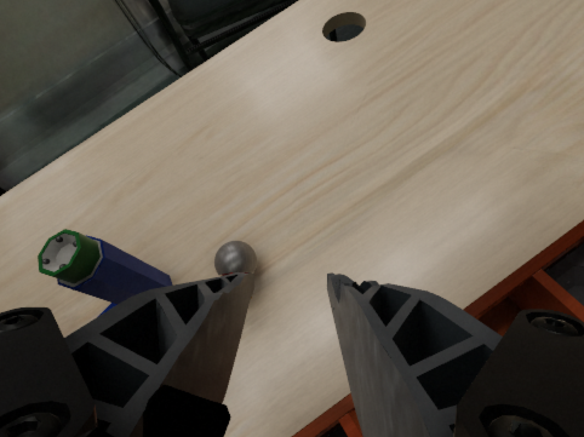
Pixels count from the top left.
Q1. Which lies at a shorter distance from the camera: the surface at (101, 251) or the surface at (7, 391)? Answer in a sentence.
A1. Between the surface at (7, 391) and the surface at (101, 251), the nearer to the camera turns out to be the surface at (7, 391).

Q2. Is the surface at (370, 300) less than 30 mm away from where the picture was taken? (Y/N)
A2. N

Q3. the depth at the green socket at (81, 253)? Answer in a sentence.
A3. The z-distance from the camera to the green socket at (81, 253) is 220 mm.

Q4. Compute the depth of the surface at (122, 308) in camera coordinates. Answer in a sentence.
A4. From the viewpoint of this photo, the surface at (122, 308) is 62 mm away.

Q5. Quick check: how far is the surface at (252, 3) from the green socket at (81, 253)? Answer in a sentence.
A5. Measured in 3D, the distance from the surface at (252, 3) to the green socket at (81, 253) is 900 mm.

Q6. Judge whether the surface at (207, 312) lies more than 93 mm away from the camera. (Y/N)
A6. N

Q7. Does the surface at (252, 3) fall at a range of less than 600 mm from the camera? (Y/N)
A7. N

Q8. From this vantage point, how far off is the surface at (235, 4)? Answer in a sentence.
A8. From the lens, the surface at (235, 4) is about 897 mm away.

